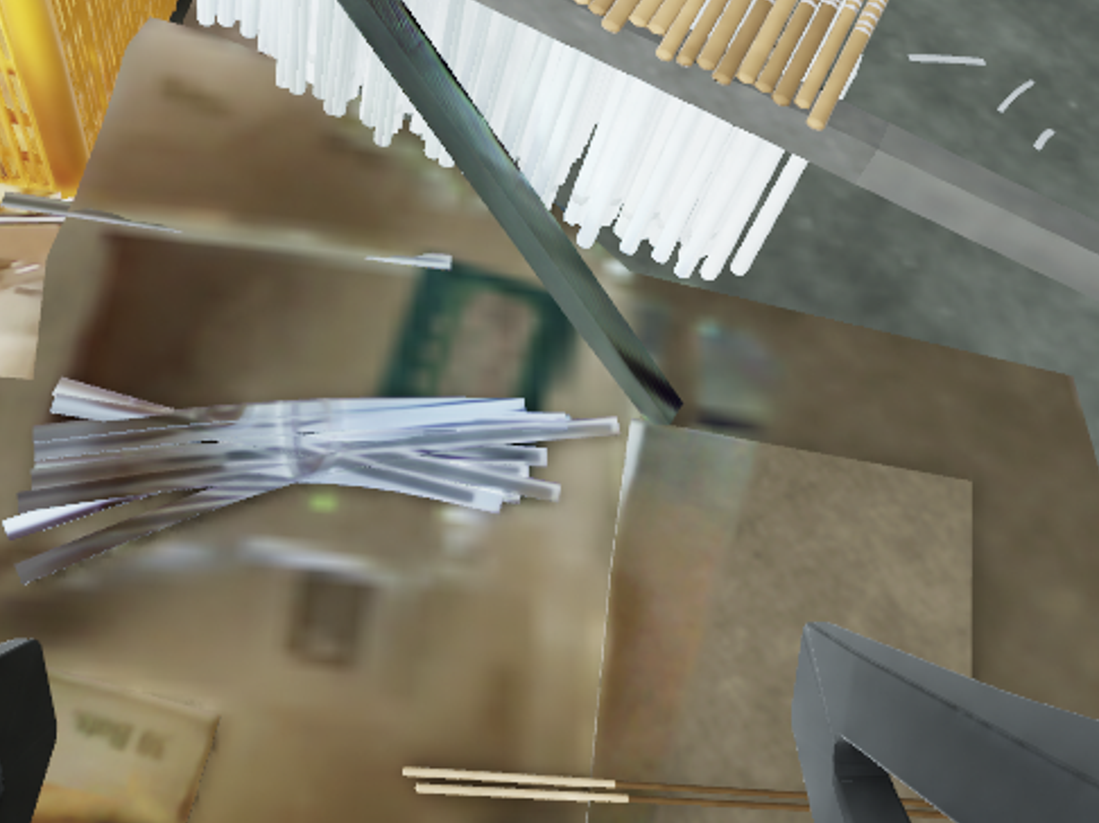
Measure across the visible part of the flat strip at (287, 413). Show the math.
Physical size ≈ 33.4 cm
Endpoints: (34, 429), (524, 399)
Size in pixels = √((524 - 34)² + (429 - 399)²) = 491 px
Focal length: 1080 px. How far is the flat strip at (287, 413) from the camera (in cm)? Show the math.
Distance from the camera = focal length · physical size / size in pixels = 1080 · 33.4 / 491 = 73.5 cm
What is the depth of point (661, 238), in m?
0.747
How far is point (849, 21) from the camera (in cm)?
58.3
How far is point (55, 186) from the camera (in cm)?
119.1
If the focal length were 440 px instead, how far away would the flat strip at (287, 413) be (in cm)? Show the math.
Distance from the camera = focal length · physical size / size in pixels = 440 · 33.4 / 491 = 29.9 cm
